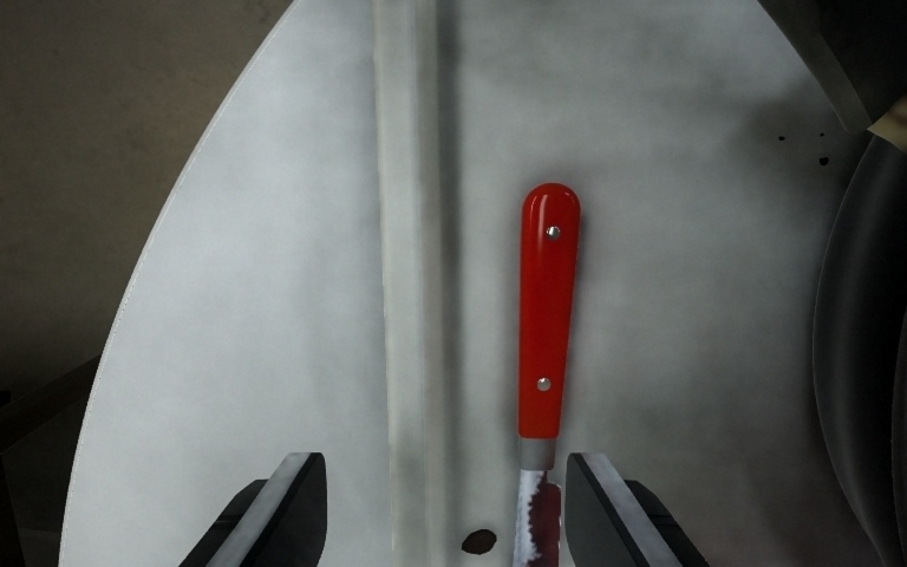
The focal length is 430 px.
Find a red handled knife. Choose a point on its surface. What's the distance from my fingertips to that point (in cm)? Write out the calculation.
Where the fingertips would meet: at (446, 486), depth: about 9.6 cm
Red handled knife: at (540, 293), depth: about 14.0 cm
Ahead = object depth - fingertip depth = 14.0 - 9.6 = 4.4 cm
Right of the fingertips: about 3.0 cm
Down from the fingertips: about -4.2 cm
Total distance = sqrt(ahead^2 + right^2 + down^2) = sqrt(4.4^2 + 3.0^2 + (-4.2)^2) = 6.8 cm
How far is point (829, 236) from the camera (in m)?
0.15
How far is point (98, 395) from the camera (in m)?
0.16
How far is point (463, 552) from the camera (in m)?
0.16
